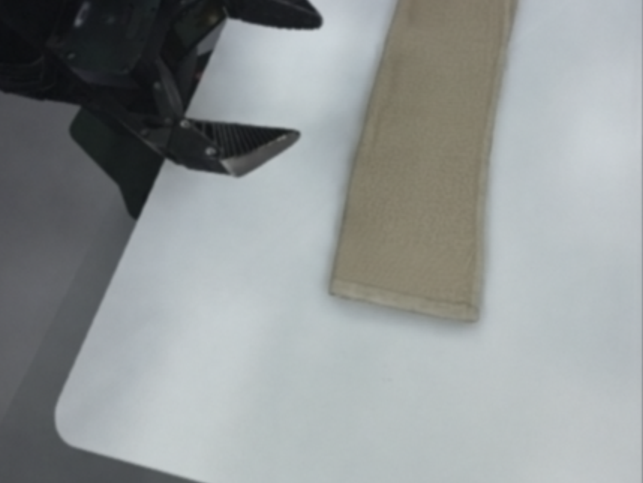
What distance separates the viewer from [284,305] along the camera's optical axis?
38.7 centimetres

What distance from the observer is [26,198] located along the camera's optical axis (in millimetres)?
1434

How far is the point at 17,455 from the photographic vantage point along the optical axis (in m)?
1.170

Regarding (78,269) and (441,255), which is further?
(78,269)

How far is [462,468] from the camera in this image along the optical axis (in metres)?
0.315

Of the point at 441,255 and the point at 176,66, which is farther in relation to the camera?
the point at 441,255

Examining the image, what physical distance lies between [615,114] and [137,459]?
69.2 centimetres

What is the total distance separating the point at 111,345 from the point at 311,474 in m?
0.255

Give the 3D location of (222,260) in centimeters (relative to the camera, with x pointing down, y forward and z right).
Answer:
(2.2, 41.3, -11.1)

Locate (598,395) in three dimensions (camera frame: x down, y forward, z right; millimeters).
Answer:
(161, 311, 292)

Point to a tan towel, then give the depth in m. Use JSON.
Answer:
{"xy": [403, 246], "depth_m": 0.373}

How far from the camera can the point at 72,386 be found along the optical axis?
397 millimetres

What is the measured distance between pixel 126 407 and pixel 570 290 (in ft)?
1.634

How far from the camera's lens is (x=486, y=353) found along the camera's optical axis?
0.340 metres

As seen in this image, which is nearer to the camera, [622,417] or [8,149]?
[622,417]

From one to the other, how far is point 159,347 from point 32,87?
0.260 meters

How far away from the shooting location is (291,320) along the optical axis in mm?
381

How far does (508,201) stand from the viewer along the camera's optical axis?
0.381 meters
